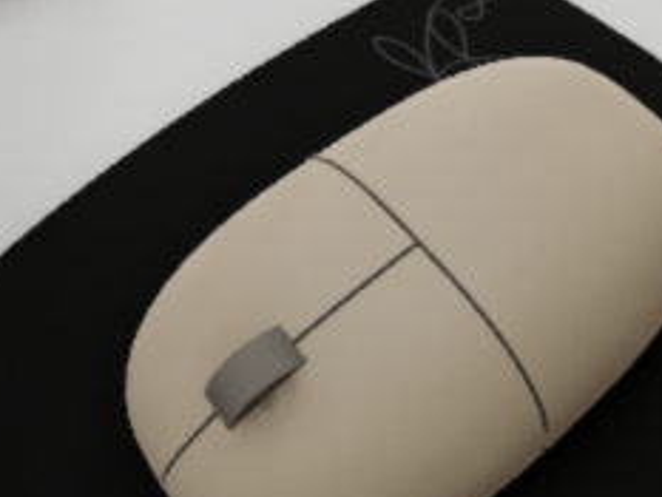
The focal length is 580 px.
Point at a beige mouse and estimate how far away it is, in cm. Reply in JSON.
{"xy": [353, 452], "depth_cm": 6.5}
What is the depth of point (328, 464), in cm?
6.4
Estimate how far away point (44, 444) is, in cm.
8.5
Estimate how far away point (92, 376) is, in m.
0.09
